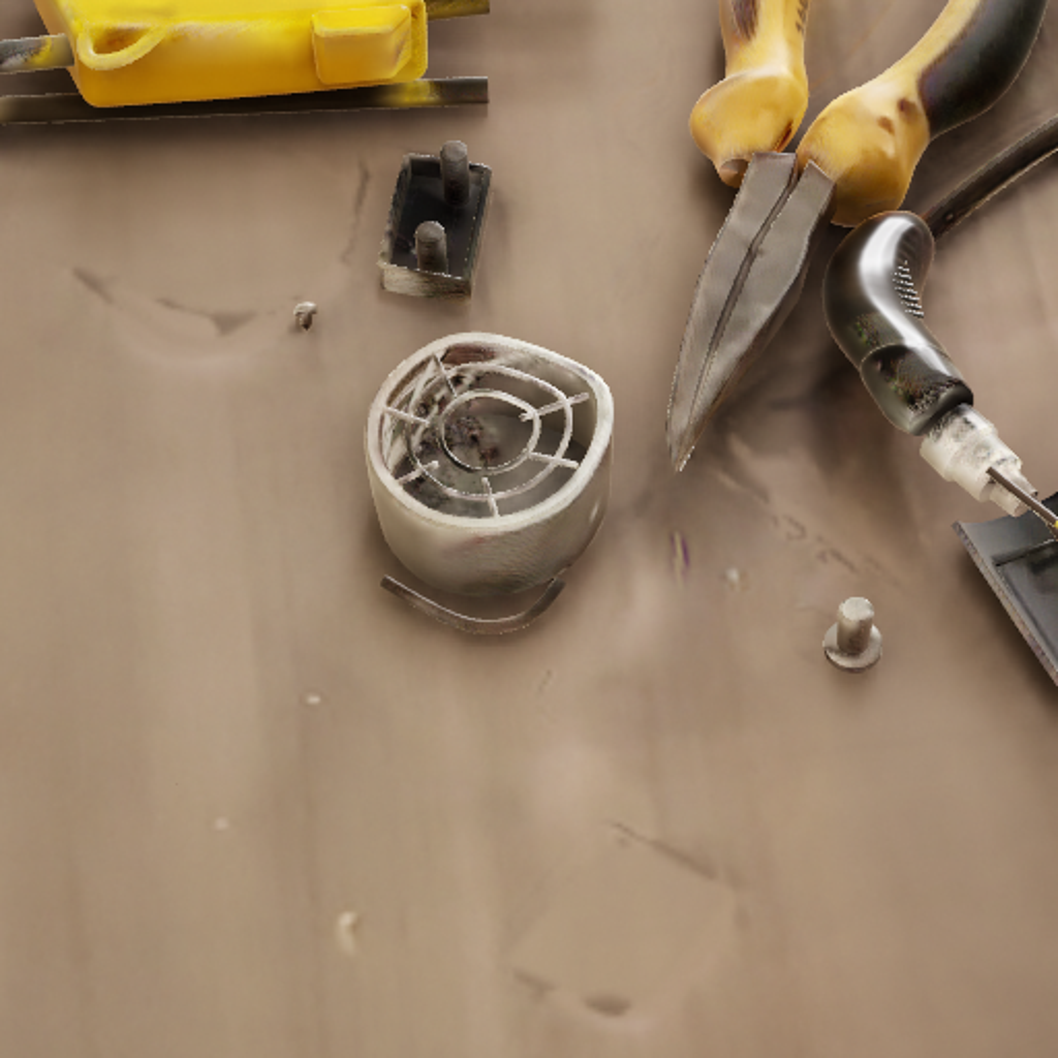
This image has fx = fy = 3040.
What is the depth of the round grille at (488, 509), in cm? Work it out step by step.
Physical size: about 5.4 cm
Edge pixels: (488, 333), (488, 634)
Apparent size = 634 - 333 = 301 px
Distance = focal length * physical size / apparent size = 3040 * 5.4 / 301 = 54.5 cm
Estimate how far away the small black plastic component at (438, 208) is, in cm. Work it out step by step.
Physical size: about 3.0 cm
Edge pixels: (421, 297), (452, 140)
Apparent size = sqrt((452 - 421)^2 + (297 - 140)^2) = 160 px
Distance = focal length * physical size / apparent size = 3040 * 3.0 / 160 = 57.0 cm
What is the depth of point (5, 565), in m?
0.53
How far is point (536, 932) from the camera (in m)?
0.48
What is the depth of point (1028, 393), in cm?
54.4
